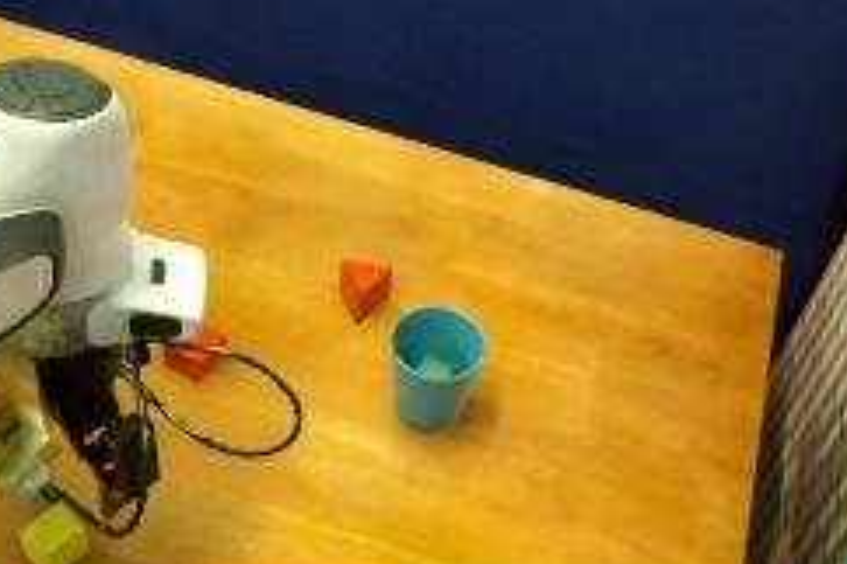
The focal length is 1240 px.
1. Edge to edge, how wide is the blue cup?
Approx. 6.9 cm.
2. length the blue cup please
Approx. 10.5 cm.
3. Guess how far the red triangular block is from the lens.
Approx. 109.8 cm.
